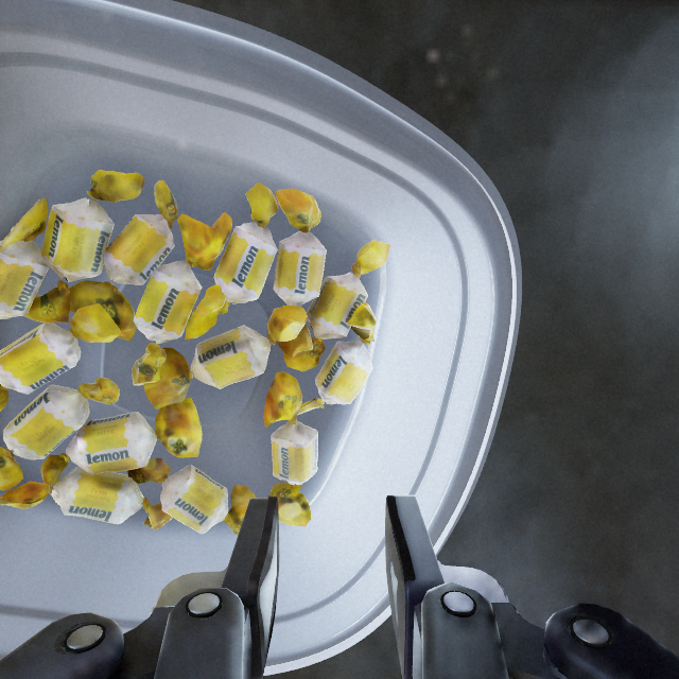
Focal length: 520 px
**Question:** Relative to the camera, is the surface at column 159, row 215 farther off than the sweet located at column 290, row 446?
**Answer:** No.

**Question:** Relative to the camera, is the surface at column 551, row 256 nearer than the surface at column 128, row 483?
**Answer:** No.

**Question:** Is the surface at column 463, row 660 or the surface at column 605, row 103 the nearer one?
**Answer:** That's the surface at column 463, row 660.

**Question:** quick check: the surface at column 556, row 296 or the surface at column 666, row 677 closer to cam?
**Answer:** Pretty sure it's the surface at column 666, row 677.

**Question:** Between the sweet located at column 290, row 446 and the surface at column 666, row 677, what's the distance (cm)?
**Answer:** Best guess: 13.0 cm.

